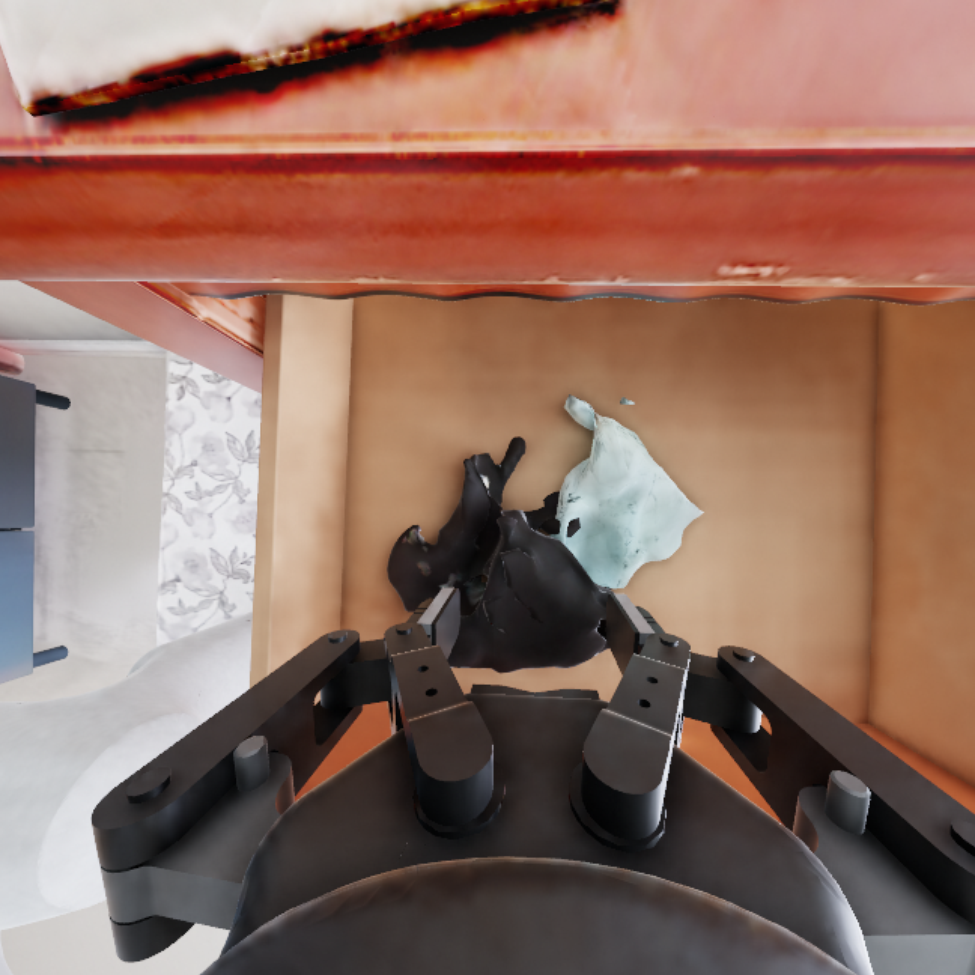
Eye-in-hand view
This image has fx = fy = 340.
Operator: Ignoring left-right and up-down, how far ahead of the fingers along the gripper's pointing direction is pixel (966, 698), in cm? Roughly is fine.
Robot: 2 cm
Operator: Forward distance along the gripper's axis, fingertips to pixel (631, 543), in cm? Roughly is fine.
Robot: 6 cm
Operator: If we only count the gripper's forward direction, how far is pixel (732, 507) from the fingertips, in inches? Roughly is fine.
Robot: 3 in
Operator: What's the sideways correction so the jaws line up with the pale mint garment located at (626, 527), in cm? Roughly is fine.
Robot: Right by 6 cm
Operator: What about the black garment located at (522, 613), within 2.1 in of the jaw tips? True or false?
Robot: True
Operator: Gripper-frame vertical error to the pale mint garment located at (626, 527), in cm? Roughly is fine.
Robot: Up by 3 cm
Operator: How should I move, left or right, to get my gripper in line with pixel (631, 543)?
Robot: Right
